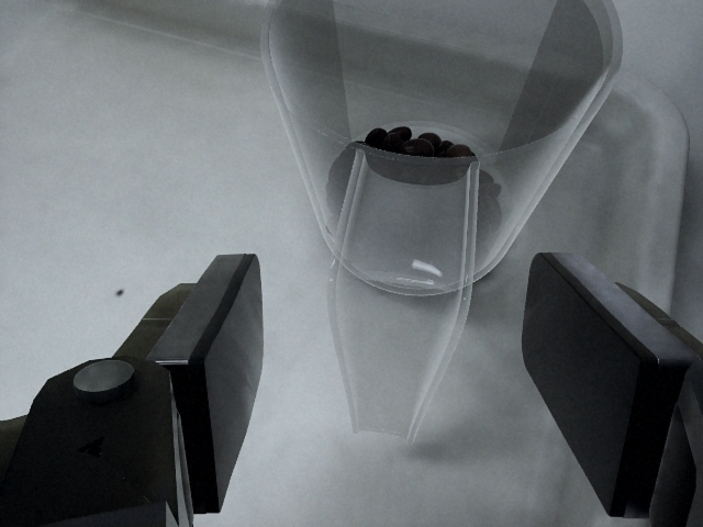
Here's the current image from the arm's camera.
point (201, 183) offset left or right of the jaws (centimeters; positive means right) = -6
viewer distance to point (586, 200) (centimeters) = 21
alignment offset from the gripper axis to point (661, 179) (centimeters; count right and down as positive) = (9, 0)
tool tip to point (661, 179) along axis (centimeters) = 9
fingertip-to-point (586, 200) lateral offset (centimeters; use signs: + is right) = 8
